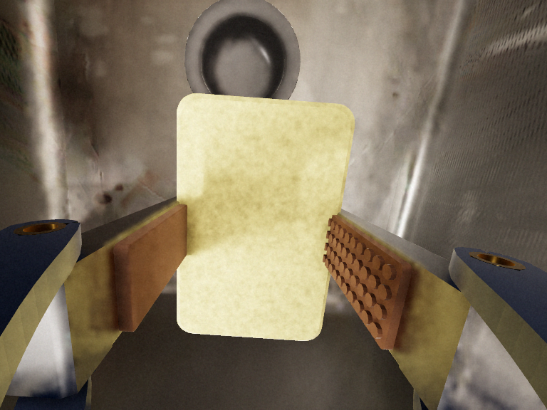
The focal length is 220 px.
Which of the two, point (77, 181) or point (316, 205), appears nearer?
point (316, 205)

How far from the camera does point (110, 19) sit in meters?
0.18

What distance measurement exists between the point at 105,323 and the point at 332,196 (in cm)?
7.3

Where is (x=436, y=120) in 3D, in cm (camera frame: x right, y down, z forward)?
(15.3, -8.1, 23.0)

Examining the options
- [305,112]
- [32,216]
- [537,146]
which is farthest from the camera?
[32,216]

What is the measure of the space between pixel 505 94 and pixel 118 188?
13.27 inches

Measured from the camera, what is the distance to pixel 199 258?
0.08 meters

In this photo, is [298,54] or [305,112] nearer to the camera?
[305,112]

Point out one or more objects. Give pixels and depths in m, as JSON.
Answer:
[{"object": "yellow sponge", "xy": [251, 229], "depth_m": 0.081}]

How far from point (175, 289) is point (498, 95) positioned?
1.093ft

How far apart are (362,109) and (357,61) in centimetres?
4.4

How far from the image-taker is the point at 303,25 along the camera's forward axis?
0.21 meters

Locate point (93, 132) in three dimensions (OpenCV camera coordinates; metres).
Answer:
(-0.182, -0.073, 0.197)

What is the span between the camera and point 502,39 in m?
0.18

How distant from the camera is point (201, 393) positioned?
5.58 inches

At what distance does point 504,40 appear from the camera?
183 millimetres

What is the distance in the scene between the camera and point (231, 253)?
82mm

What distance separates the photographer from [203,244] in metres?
0.08
